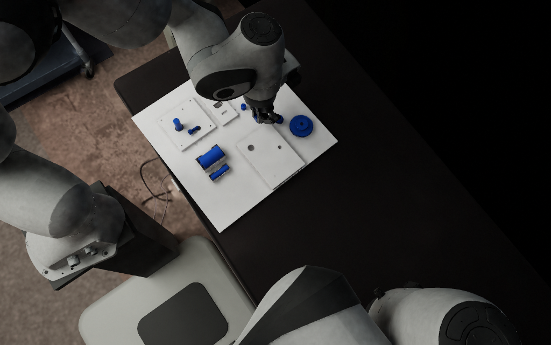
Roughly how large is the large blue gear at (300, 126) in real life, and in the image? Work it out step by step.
Physical size ~ 6.1 cm
Edges: (289, 126), (313, 126)
Apparent size = 313 - 289 = 24 px
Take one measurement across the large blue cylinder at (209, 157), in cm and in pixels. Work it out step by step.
Physical size ~ 6.1 cm
Edges: (200, 164), (221, 150)
Apparent size = sqrt((221 - 200)**2 + (164 - 150)**2) = 25 px
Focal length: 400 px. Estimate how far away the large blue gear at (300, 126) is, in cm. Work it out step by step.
Distance = focal length * physical size / apparent size = 400 * 6.1 / 24 = 101.7 cm
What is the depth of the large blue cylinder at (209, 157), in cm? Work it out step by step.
Distance = focal length * physical size / apparent size = 400 * 6.1 / 25 = 97.6 cm
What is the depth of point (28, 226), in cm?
57.3
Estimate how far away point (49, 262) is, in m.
0.84
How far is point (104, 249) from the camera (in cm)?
90.9
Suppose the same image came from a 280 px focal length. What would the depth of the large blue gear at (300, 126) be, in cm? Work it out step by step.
Distance = focal length * physical size / apparent size = 280 * 6.1 / 24 = 71.2 cm
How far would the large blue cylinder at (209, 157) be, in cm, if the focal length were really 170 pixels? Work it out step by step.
Distance = focal length * physical size / apparent size = 170 * 6.1 / 25 = 41.5 cm
